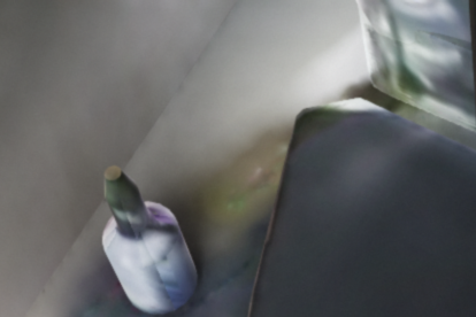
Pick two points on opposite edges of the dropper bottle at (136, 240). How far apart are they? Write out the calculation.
Actual span ≈ 1.9 cm
Endpoints: (105, 253), (177, 224)
Span in the image = √((177 - 105)² + (253 - 224)²) = 78 px
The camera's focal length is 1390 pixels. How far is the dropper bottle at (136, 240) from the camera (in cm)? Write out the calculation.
Distance from the camera = focal length × actual span / span in the image = 1390 × 1.9 / 78 = 33.9 cm
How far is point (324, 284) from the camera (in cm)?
32.2
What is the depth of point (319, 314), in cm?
31.8
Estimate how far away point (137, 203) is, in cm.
32.2
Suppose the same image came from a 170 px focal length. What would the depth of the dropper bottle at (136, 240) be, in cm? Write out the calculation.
Distance from the camera = focal length × actual span / span in the image = 170 × 1.9 / 78 = 4.1 cm
